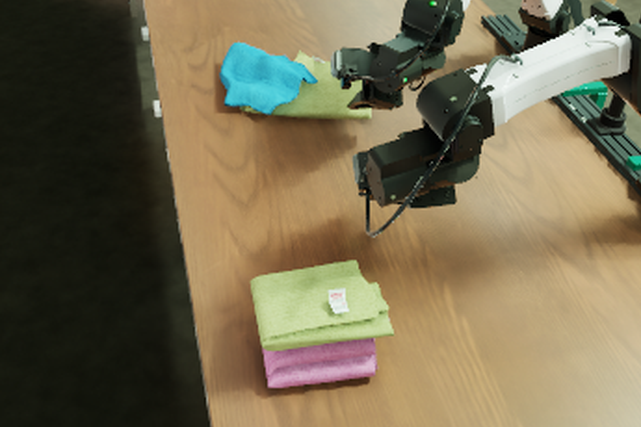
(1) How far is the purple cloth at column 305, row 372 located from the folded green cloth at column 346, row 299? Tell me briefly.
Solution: roughly 9.6 cm
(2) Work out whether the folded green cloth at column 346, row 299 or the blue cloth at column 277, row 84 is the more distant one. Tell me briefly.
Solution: I think the blue cloth.
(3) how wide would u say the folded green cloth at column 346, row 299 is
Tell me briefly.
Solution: Probably around 15.1 cm.
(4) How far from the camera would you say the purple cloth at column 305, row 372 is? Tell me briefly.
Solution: 88.7 cm.
